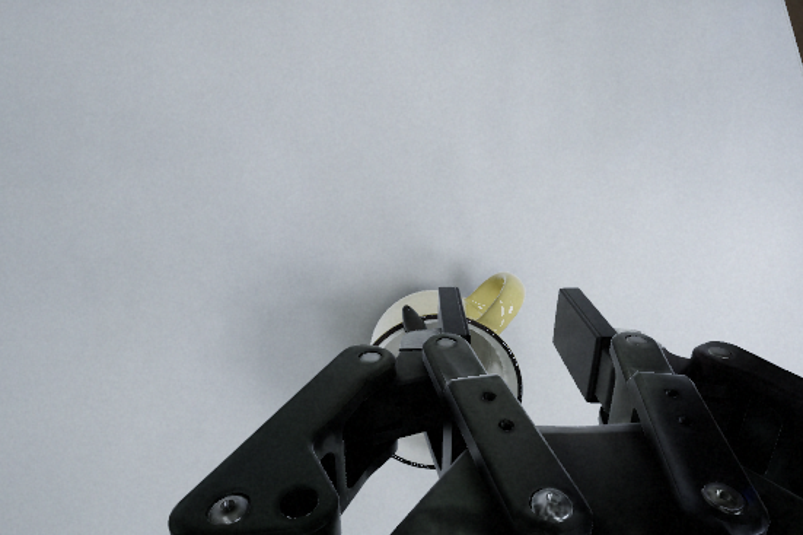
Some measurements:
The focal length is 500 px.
Query: Do I correct left or right to get aligned with the spot at <152, 532>?
Result: Compared with the jaws, the spot at <152, 532> is off to the left.
Query: How far ahead of the fingertips, in the direction they point, is the spot at <152, 532>? No need to be exact.
Result: The forward distance from the fingertips along the gripper's pointing direction to the spot at <152, 532> is 15 cm.
